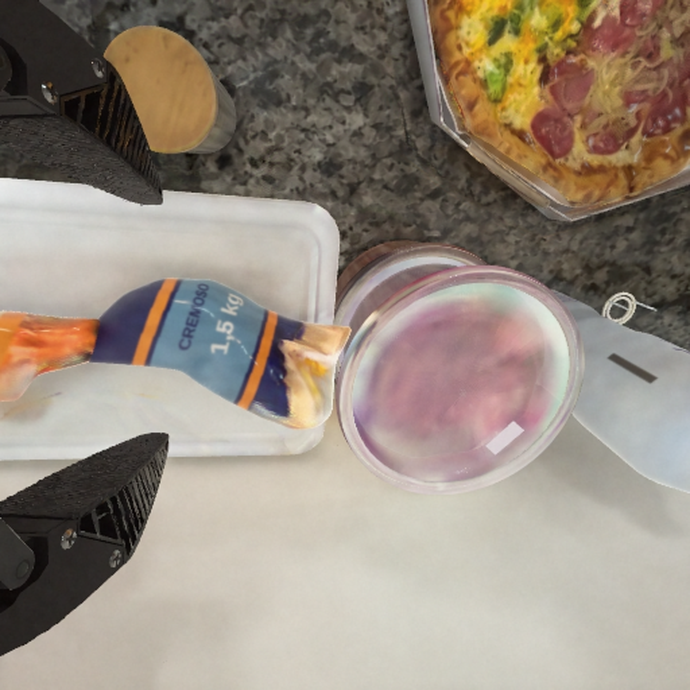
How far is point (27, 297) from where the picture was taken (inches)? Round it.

10 inches

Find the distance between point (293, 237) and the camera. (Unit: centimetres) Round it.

26 centimetres

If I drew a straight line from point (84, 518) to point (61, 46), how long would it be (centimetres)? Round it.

12 centimetres

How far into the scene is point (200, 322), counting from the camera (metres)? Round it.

0.22 metres

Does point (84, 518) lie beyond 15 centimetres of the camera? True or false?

false

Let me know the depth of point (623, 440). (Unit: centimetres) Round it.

27 centimetres

